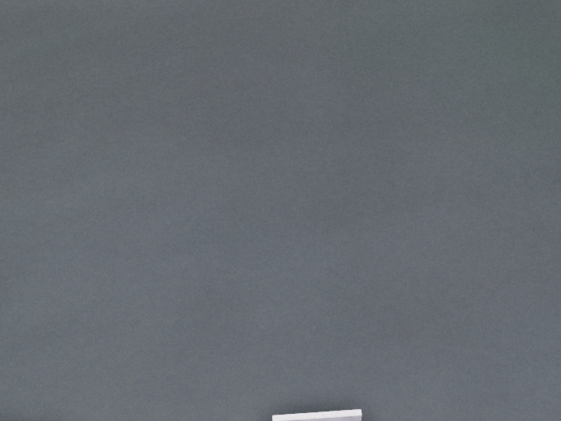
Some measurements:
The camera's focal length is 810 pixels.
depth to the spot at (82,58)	216 millimetres.
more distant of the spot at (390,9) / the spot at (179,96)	The spot at (390,9).
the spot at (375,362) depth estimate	142 millimetres.
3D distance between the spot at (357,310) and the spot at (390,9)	114 millimetres.
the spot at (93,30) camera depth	227 millimetres.
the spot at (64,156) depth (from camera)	186 millimetres.
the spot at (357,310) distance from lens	151 millimetres.
